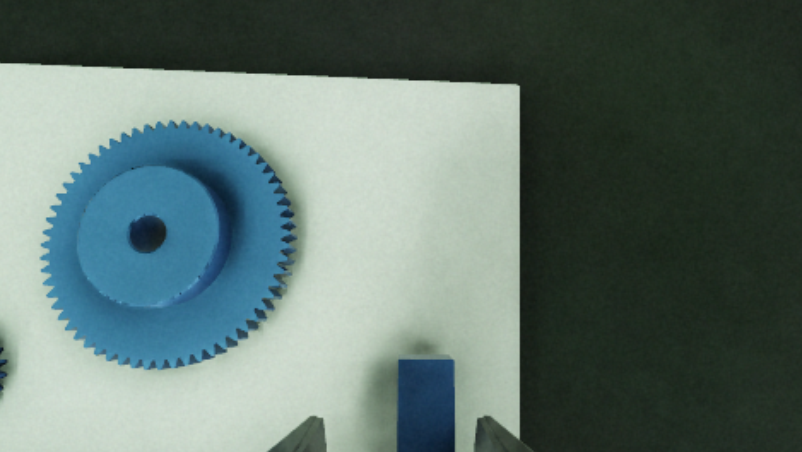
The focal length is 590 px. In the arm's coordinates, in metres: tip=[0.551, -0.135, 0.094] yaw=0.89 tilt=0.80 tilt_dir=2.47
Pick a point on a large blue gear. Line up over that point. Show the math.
Large blue gear: pixel (188, 238)
Where the gripper would land: (401, 419)
Error right in the picture ≈ -0.048 m
Error up in the picture ≈ 0.041 m
Picture right, in the arm's axes = (cos(yaw), sin(yaw)) = (cos(0.89), sin(0.89)) = (0.629, 0.777)
Picture up, in the arm's axes = (-sin(yaw), cos(yaw)) = (-0.777, 0.629)
Move = error right × picture right + error up × picture up = -0.048 × (0.629, 0.777) + 0.041 × (-0.777, 0.629) = (-0.062, -0.012) m
Target = tip + move = (0.551, -0.135) + (-0.062, -0.012) = (0.489, -0.147) m
Length of the move = √((-0.062)² + (-0.012)²) = 0.063 m
Lined up before moving (within 0.02 m)? 0.063 ≥ 0.02, so no
